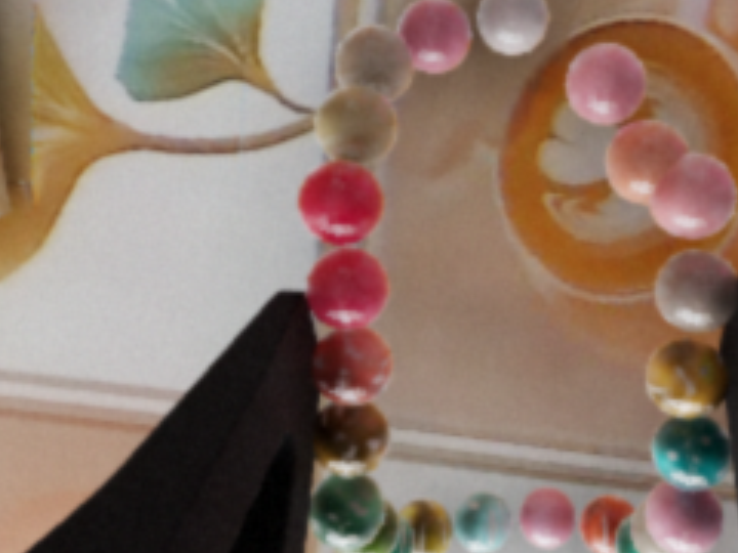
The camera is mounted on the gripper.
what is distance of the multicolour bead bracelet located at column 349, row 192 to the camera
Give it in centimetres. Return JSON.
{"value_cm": 8.7}

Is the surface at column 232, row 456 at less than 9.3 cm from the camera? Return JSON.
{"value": true}

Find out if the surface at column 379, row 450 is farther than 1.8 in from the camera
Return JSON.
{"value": true}

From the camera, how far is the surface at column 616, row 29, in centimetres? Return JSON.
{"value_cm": 12.4}

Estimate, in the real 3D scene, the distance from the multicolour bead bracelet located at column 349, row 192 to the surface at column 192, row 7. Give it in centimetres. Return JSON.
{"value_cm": 6.3}

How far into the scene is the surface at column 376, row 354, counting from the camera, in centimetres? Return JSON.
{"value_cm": 9.4}

